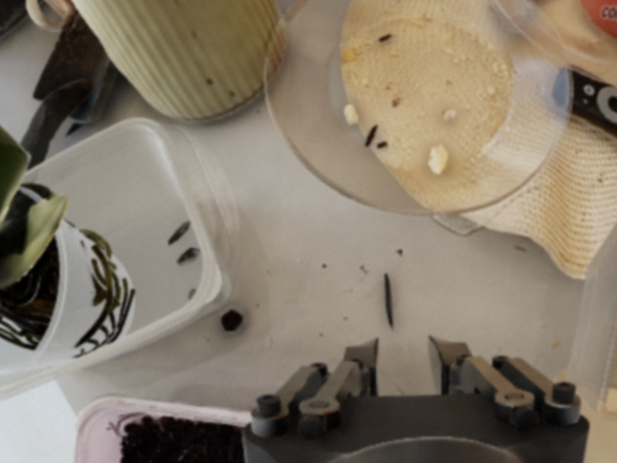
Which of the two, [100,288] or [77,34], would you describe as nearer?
[100,288]

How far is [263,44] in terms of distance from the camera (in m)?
0.333

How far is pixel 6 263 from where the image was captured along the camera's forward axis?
24.5 centimetres

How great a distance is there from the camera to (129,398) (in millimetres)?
264

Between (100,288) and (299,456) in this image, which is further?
(100,288)

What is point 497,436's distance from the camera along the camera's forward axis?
0.110 m

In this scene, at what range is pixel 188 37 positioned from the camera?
0.280 m

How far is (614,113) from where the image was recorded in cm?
30.9

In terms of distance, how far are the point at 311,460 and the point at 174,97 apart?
0.953 ft

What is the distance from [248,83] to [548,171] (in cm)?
22.3

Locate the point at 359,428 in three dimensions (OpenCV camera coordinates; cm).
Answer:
(1.3, 5.2, 12.2)

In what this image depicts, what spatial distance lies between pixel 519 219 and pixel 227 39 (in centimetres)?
22.0

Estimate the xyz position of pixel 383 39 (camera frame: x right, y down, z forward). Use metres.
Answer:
(0.058, -0.150, 0.362)

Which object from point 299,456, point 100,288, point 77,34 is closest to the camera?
point 299,456

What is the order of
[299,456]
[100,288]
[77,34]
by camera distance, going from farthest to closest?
[77,34], [100,288], [299,456]

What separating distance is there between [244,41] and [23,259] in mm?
196

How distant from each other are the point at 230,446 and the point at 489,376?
20.4 centimetres

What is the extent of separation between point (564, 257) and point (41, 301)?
331 millimetres

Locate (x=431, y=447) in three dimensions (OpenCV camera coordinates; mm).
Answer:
(23, 42, 87)

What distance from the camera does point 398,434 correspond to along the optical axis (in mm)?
117

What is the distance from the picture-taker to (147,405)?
0.261 metres

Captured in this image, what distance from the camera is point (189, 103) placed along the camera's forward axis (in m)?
0.344
